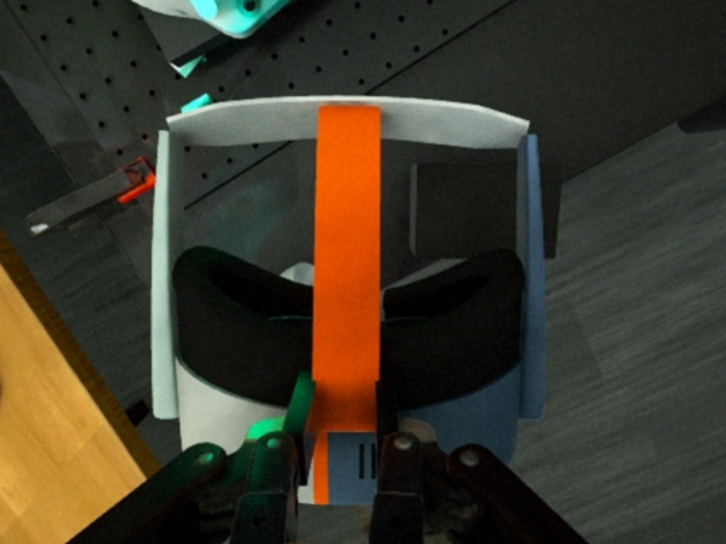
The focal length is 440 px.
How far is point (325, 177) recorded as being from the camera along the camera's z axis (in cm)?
16.9

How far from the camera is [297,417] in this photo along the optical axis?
14.4 centimetres

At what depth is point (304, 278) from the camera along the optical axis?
0.39 meters

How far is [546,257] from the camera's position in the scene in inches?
13.29

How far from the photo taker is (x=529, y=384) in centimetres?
19.1

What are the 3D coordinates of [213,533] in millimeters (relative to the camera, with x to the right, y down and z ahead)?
(-43, 75, 127)

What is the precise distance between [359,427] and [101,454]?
1.309ft

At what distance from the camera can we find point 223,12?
0.30 m

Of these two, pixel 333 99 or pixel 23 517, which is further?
pixel 23 517

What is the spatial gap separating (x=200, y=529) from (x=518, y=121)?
0.17 meters

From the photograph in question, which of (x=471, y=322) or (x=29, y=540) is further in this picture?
(x=29, y=540)

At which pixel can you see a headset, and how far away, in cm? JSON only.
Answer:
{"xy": [484, 363], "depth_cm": 17.9}

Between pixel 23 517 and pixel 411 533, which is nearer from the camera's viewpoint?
pixel 411 533

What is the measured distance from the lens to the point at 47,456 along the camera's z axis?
1.462 ft

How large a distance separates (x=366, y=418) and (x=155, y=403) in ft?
0.32

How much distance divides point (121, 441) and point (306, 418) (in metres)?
0.39

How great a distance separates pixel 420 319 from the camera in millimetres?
231

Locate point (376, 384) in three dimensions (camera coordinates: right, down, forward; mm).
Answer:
(5, 42, 161)
